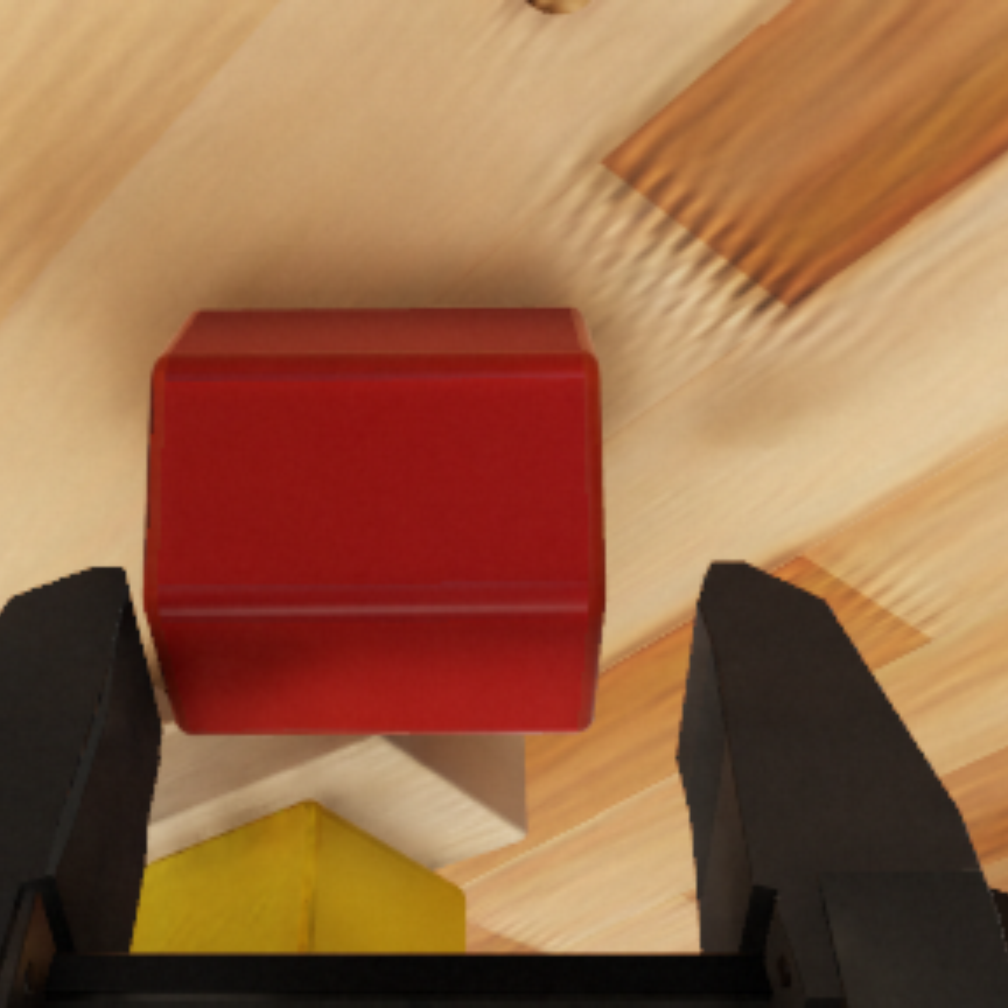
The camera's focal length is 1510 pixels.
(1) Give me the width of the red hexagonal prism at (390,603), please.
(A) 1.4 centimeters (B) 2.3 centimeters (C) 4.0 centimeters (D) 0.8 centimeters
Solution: (C) 4.0 centimeters
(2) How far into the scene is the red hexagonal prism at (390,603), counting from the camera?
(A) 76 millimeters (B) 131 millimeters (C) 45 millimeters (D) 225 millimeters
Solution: (B) 131 millimeters
